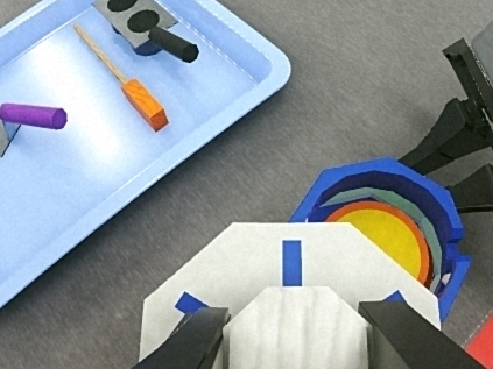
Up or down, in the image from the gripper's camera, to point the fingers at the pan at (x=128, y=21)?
Up

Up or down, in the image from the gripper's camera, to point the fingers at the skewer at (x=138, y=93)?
Up

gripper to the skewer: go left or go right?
Left

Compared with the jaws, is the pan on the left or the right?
Left

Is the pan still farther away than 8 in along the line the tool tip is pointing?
Yes

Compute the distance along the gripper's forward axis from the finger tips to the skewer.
Roughly 10.3 in

